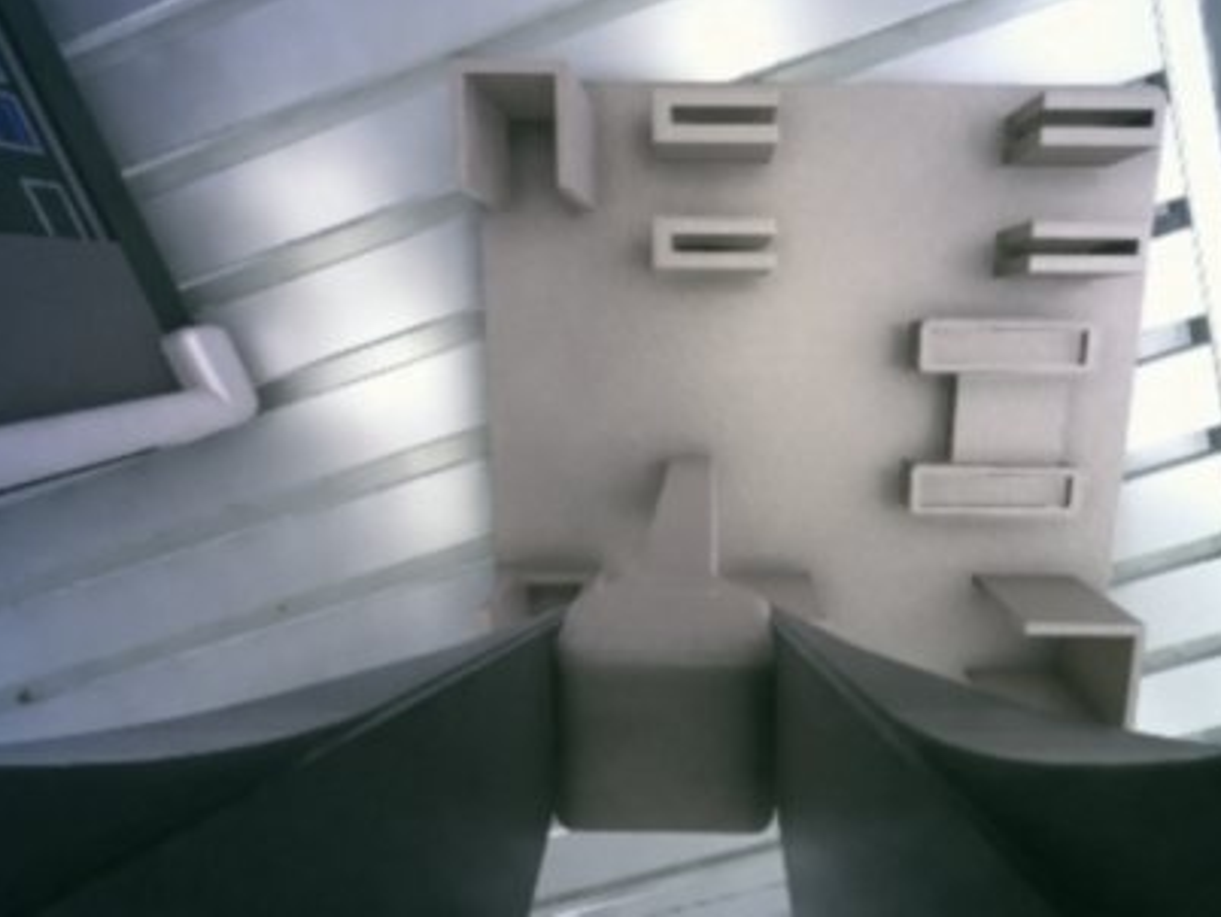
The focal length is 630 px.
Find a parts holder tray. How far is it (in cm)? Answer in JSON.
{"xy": [694, 268], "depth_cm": 18.4}
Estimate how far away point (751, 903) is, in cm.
27.0
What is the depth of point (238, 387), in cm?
21.5
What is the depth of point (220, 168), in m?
0.221
